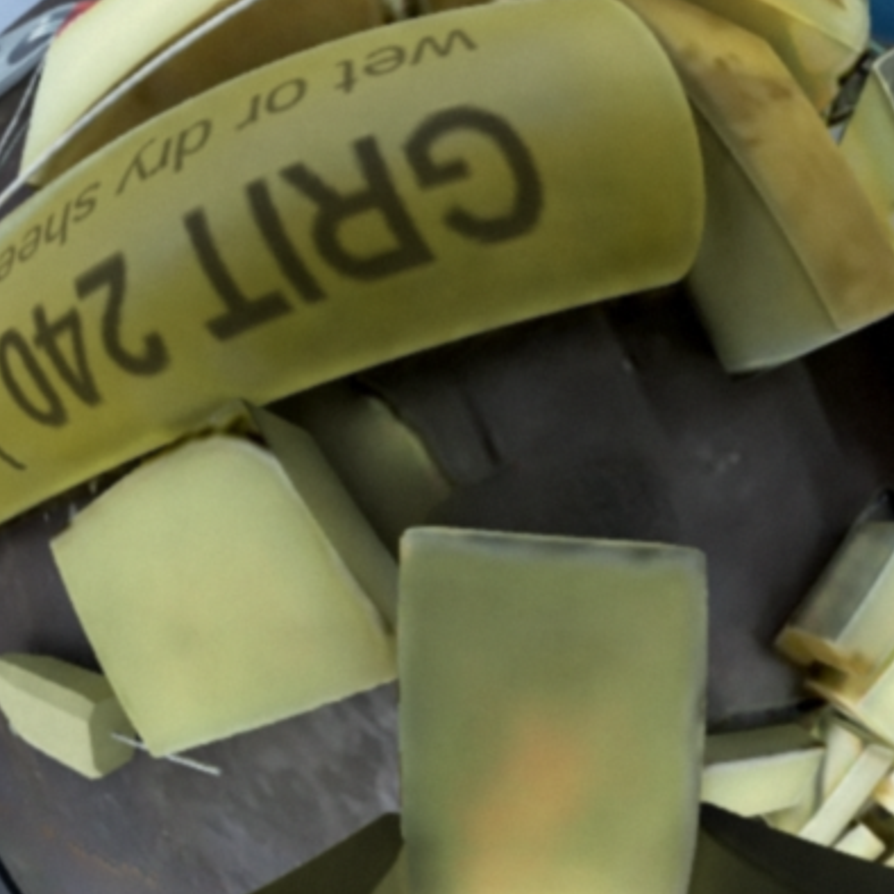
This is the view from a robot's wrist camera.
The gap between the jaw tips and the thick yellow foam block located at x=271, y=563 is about 6.3 cm.
